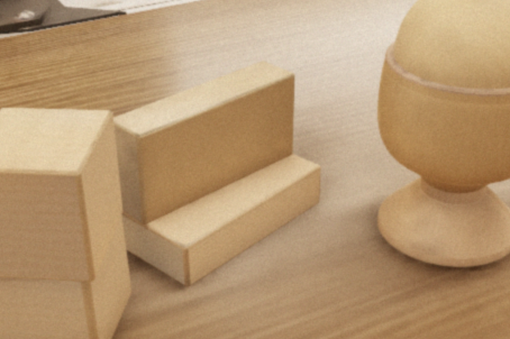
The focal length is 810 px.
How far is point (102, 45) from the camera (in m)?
0.395
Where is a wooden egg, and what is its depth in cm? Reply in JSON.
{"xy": [499, 21], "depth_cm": 20.2}
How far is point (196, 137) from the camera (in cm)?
23.4
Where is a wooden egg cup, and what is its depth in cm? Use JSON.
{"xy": [461, 149], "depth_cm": 21.2}
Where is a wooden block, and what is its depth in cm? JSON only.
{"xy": [222, 146], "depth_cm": 24.2}
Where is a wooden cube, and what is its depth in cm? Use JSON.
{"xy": [23, 227], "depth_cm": 18.3}
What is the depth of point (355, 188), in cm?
27.5
